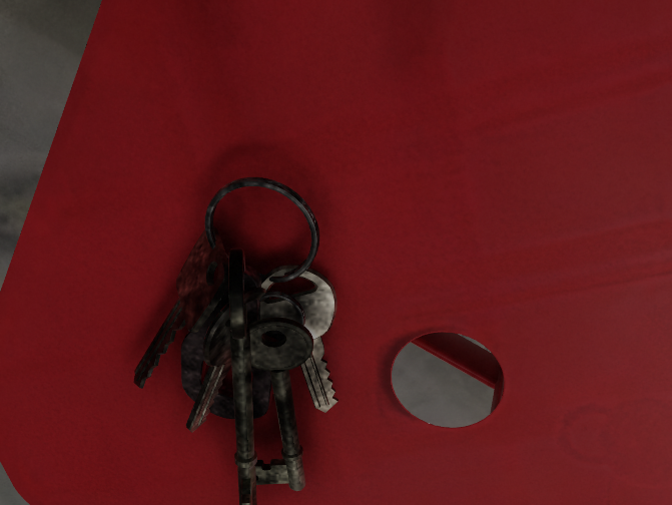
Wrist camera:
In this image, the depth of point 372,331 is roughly 25.0 centimeters.
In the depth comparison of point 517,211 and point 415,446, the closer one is point 517,211.
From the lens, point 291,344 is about 24.0 centimeters away.
